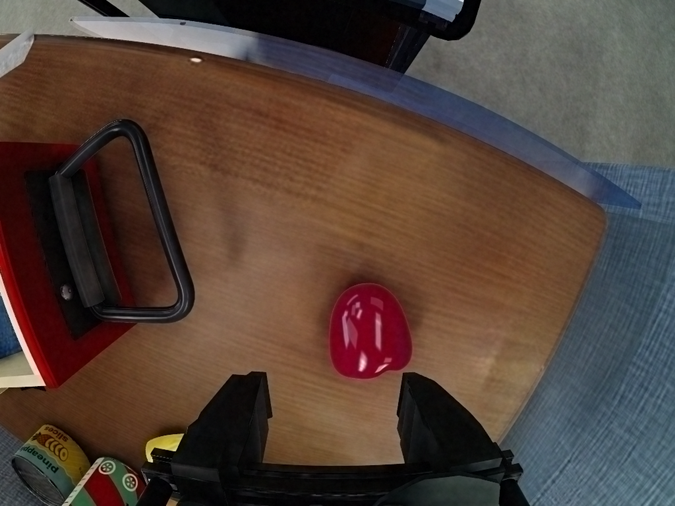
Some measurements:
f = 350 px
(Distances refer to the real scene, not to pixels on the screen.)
(1) Between the point at (x=379, y=105) and the point at (x=577, y=60), how far is it?
Solution: 101.7 centimetres
(2) What's the camera depth reading for the point at (x=317, y=259)?
Solution: 18.8 centimetres
(3) Need the camera-distance difference: the point at (x=569, y=308) minus the red toy at pixel (x=369, y=335).
Solution: 3.8 centimetres
(4) Straight-line distance, the drawer at pixel (x=64, y=270) to the red toy at pixel (x=369, y=335)?
Solution: 15.2 centimetres
